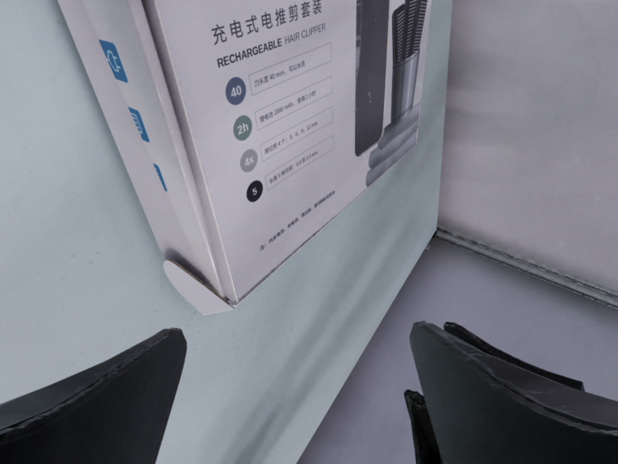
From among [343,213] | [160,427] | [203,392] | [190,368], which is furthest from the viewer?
[343,213]

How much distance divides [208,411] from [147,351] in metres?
0.34

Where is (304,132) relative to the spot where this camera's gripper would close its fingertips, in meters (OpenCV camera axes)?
(0.002, -0.094, 0.105)

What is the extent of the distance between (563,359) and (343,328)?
1.592 feet

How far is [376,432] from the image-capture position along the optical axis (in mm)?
787

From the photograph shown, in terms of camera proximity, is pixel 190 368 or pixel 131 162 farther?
pixel 190 368

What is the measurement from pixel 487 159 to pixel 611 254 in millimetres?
301

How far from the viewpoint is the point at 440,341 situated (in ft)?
0.37

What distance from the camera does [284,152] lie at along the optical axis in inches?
9.09

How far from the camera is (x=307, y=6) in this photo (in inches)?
8.06

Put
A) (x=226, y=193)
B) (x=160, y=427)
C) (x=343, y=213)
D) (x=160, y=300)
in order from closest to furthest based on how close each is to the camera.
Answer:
(x=160, y=427), (x=226, y=193), (x=160, y=300), (x=343, y=213)

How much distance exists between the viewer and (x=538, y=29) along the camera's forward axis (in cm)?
51.1

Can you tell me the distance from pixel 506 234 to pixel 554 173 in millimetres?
229

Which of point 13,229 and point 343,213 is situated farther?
point 343,213

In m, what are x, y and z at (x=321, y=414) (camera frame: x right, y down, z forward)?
(0.025, 0.363, 0.753)

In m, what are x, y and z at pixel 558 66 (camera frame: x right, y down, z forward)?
(0.349, -0.231, 0.532)

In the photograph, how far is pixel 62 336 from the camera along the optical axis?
0.764 ft

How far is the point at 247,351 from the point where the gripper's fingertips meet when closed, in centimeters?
31.1

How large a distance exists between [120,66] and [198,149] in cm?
4.7

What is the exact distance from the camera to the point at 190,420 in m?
0.38

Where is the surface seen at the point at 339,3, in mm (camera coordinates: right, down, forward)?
(18, -135, 225)

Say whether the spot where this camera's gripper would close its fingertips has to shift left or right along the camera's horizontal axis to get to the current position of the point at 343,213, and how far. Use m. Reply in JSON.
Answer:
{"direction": "right", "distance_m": 0.049}

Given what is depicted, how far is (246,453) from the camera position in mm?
527

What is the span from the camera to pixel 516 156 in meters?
0.69

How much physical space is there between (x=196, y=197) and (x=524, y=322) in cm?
86.0

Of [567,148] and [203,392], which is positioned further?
[567,148]

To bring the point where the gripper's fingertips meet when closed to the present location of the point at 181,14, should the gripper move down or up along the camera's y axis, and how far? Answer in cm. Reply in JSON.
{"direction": "up", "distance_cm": 11.7}
